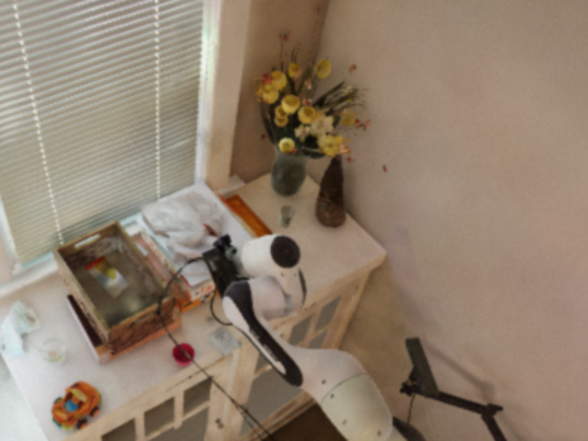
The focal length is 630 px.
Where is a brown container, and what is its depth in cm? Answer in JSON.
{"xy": [113, 319], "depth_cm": 165.7}
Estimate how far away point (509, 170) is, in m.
1.466
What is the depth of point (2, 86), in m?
1.305
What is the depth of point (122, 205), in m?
1.795
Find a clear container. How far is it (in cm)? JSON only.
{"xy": [44, 333], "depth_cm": 161.9}
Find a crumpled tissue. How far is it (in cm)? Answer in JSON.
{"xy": [9, 337], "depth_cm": 165.0}
